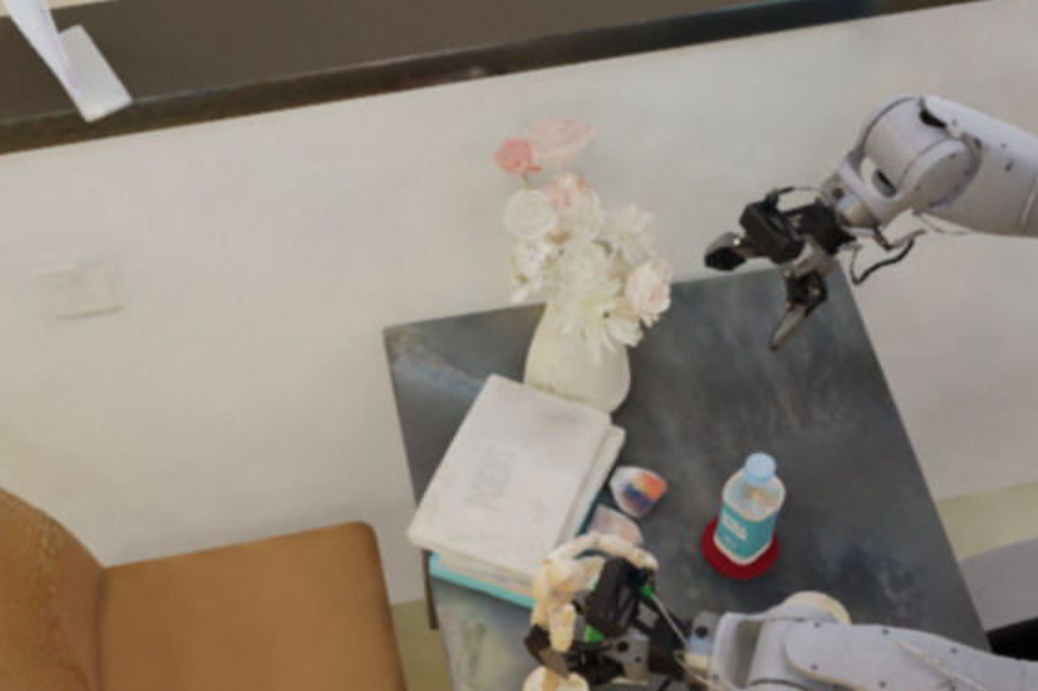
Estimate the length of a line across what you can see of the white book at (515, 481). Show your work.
Actual span ~ 16.1 cm
Edge pixels: (446, 451), (576, 507)
Apparent span = sqrt((576 - 446)**2 + (507 - 451)**2) = 142 px
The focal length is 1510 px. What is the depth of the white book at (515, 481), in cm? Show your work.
Depth = focal length * actual span / apparent span = 1510 * 16.1 / 142 = 171.2 cm
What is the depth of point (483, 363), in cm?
186.9
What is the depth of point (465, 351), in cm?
187.8
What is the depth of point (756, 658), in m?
1.38
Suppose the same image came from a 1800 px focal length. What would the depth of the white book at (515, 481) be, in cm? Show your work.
Depth = focal length * actual span / apparent span = 1800 * 16.1 / 142 = 204.1 cm
